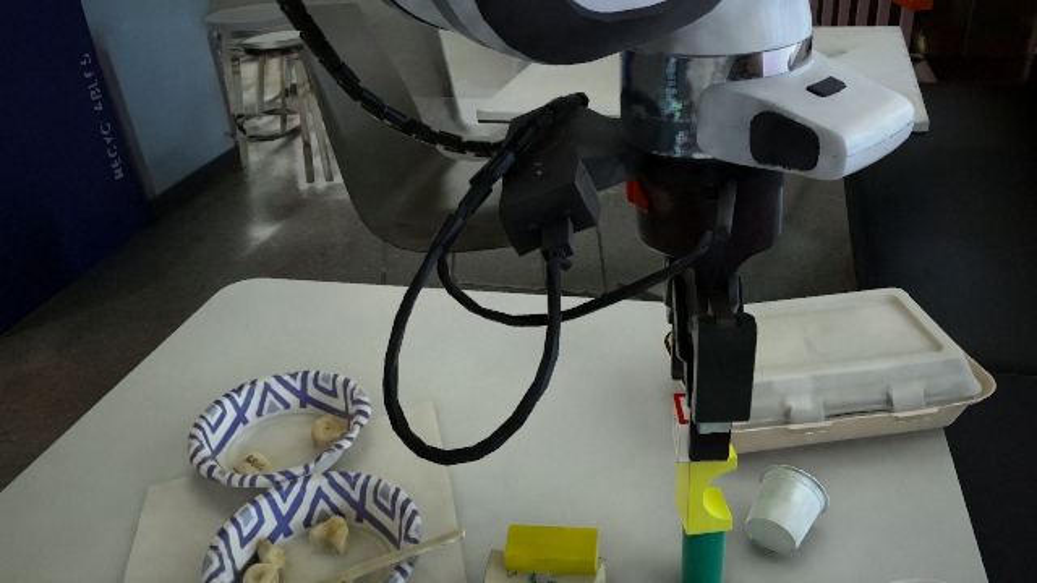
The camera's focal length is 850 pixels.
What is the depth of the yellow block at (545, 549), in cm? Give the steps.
True span ≈ 6.0 cm
Edges: (505, 547), (597, 552)
Span in pixels = √((597 - 505)² + (552 - 547)²) = 92 px
Depth = focal length × true span / span in pixels = 850 × 6.0 / 92 = 55.4 cm
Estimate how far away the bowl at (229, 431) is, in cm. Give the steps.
True span ≈ 15.1 cm
Edges: (188, 456), (370, 400)
Span in pixels = √((370 - 188)² + (456 - 400)²) = 190 px
Depth = focal length × true span / span in pixels = 850 × 15.1 / 190 = 67.6 cm
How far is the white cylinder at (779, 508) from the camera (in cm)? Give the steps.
True span ≈ 6.2 cm
Edges: (754, 542), (808, 472)
Span in pixels = √((808 - 754)² + (542 - 472)²) = 88 px
Depth = focal length × true span / span in pixels = 850 × 6.2 / 88 = 59.9 cm
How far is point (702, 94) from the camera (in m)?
0.367
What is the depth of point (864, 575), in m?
0.579
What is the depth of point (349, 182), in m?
1.755
